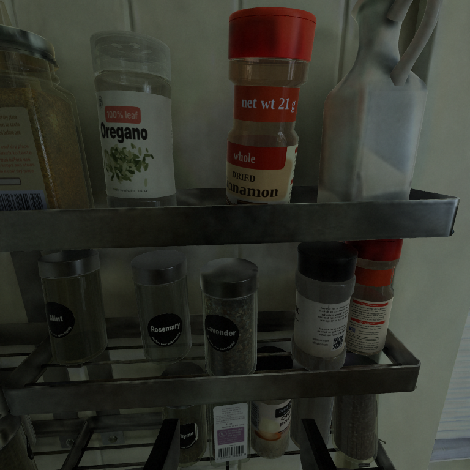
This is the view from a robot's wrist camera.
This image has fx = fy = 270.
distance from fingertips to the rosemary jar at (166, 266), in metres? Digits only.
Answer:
0.116
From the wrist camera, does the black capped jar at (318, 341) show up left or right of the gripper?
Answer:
right
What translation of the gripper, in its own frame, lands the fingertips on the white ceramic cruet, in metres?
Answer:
0.079 right, 0.176 up, 0.012 forward
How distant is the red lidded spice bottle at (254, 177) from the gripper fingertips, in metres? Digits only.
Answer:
0.133
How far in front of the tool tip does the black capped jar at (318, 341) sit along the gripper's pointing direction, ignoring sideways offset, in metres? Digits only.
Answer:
0.074
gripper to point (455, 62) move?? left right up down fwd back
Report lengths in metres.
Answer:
0.166 right, 0.230 up, 0.068 forward
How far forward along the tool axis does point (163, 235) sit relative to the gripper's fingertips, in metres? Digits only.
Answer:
0.027
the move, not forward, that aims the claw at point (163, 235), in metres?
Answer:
0.046 left, 0.098 up
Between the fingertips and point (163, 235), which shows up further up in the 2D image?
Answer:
point (163, 235)
